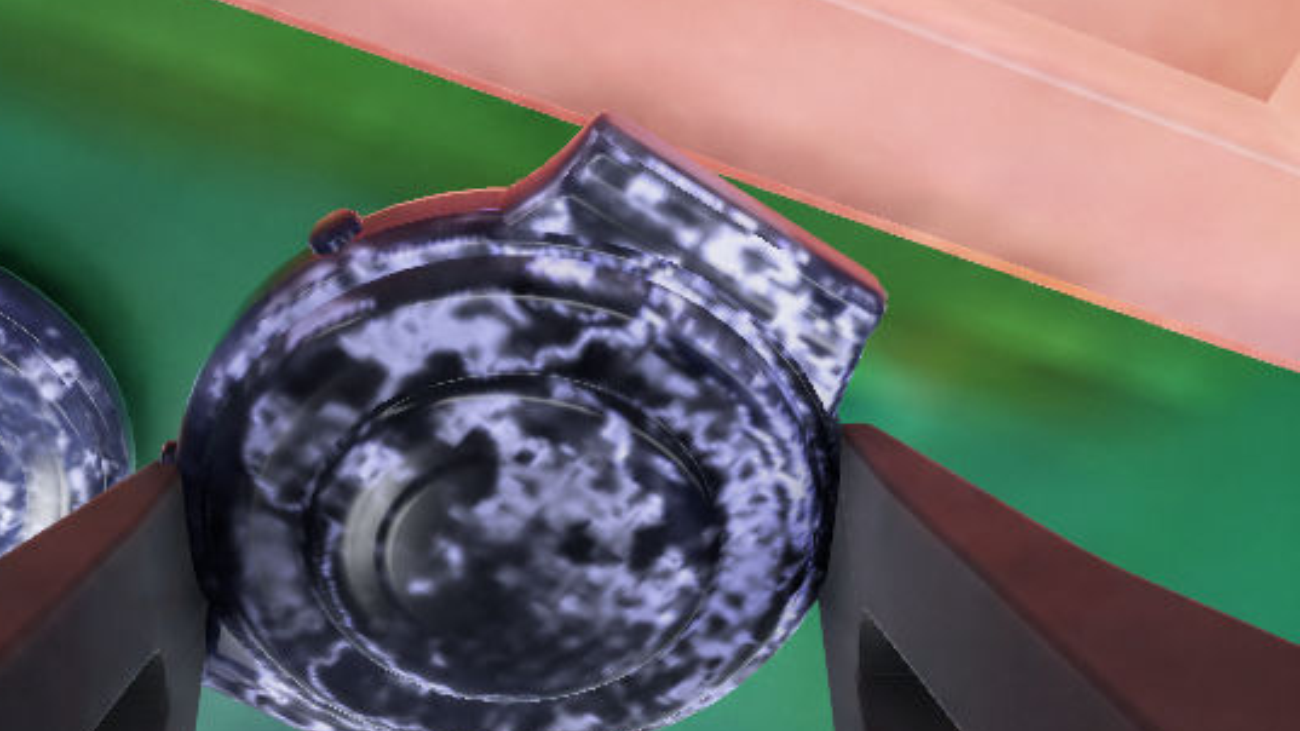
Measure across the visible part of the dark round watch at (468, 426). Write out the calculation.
Real size ≈ 4.6 cm
Edges: (230, 316), (822, 589)
Size in pixels = √((822 - 230)² + (589 - 316)²) = 652 px
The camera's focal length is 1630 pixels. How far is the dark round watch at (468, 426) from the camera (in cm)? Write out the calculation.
Distance = focal length · real size / size in pixels = 1630 · 4.6 / 652 = 11.5 cm
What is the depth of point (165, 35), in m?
0.15
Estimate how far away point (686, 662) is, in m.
0.12
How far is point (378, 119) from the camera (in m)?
0.15
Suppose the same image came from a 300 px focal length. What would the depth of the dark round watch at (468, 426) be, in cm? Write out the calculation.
Distance = focal length · real size / size in pixels = 300 · 4.6 / 652 = 2.1 cm
